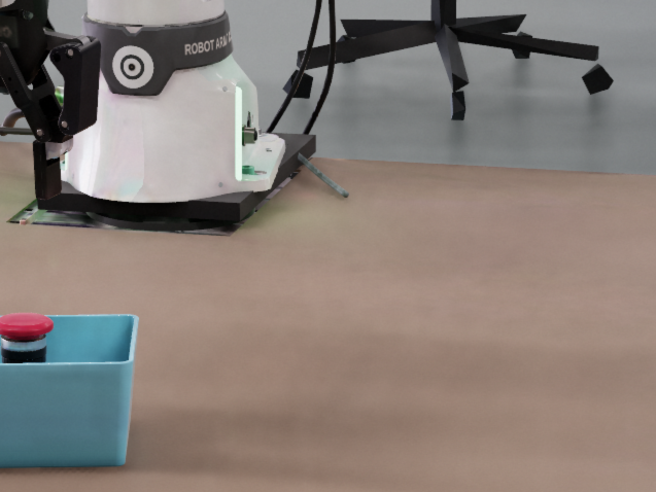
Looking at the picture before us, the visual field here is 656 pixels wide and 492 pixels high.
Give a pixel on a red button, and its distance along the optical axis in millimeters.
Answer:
(26, 332), 2058 millimeters

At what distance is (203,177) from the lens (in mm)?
2603

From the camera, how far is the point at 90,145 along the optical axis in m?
2.620

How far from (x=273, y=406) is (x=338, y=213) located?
1.653 ft

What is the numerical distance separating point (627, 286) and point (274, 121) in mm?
488

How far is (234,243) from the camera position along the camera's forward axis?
2.555m

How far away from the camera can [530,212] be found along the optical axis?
264.0 cm

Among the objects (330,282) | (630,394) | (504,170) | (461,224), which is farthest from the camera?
(504,170)

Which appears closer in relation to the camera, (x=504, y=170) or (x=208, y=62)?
(x=208, y=62)

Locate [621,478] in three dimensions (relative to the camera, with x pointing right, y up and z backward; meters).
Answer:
(0.181, -0.143, -2.014)

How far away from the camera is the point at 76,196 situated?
2.620 m

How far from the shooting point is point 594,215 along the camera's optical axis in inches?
103.50

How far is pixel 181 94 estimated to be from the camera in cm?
258.9

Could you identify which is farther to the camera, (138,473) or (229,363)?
(229,363)

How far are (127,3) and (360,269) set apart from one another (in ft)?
0.959

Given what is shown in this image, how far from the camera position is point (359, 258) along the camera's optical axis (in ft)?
8.230

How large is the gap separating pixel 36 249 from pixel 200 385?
37.9cm

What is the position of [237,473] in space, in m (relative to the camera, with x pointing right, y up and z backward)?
(-0.056, -0.142, -2.027)
